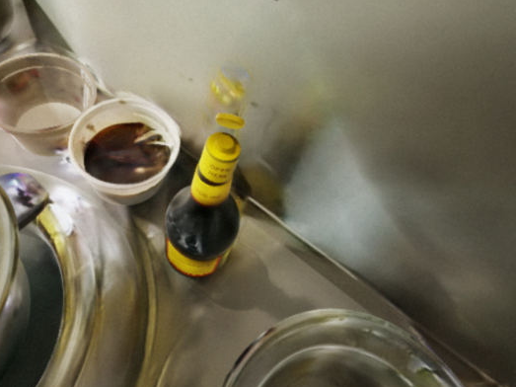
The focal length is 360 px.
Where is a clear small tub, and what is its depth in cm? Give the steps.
Location: (15, 99)
Endpoints: (12, 139), (56, 54)
Size in the image = sqrt((56 - 12)**2 + (139 - 54)**2) = 96 px
Real size ~ 14.8 cm
Distance from the camera = focal length * real size / size in the image = 360 * 14.8 / 96 = 55.5 cm
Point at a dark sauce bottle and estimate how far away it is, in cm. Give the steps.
Location: (189, 243)
Endpoints: (166, 209), (236, 236)
Size in the image = sqrt((236 - 166)**2 + (236 - 209)**2) = 75 px
Real size ~ 8.5 cm
Distance from the camera = focal length * real size / size in the image = 360 * 8.5 / 75 = 40.8 cm
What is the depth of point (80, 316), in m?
0.385
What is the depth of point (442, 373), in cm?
40.3
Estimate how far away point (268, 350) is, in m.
0.406
